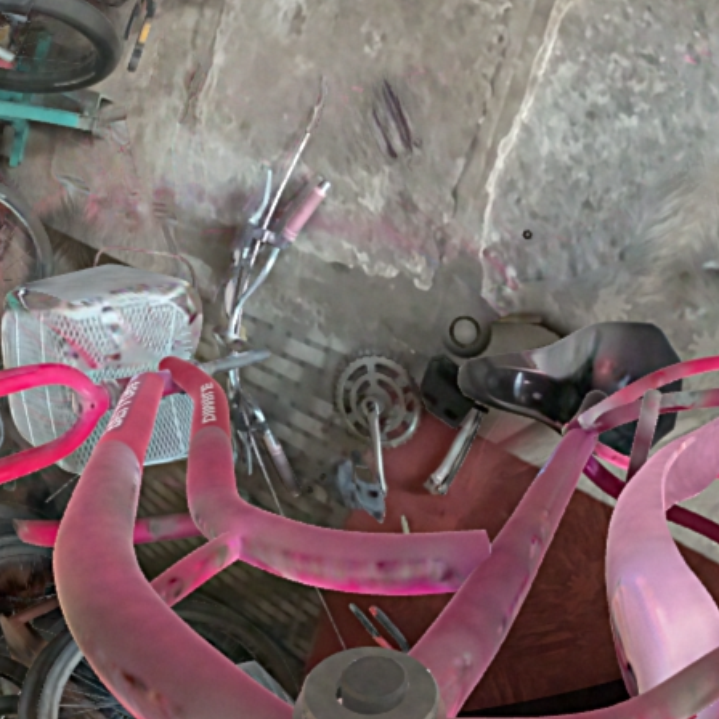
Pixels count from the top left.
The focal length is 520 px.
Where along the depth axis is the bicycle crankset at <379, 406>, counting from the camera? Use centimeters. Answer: Roughly 74.8cm from the viewpoint.
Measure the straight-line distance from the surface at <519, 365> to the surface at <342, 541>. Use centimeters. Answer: Looks like 38.5cm.
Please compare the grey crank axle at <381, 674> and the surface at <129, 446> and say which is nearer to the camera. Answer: That would be the grey crank axle at <381, 674>.
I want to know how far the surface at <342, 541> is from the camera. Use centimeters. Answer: 22.5cm, roughly.
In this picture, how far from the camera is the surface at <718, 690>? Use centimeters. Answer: Close to 9.8cm.
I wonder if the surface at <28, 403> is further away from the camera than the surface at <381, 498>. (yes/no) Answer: No.
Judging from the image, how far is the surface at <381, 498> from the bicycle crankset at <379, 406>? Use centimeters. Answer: The distance is about 13.3cm.
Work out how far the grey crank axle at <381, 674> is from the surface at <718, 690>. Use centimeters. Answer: About 9.5cm.
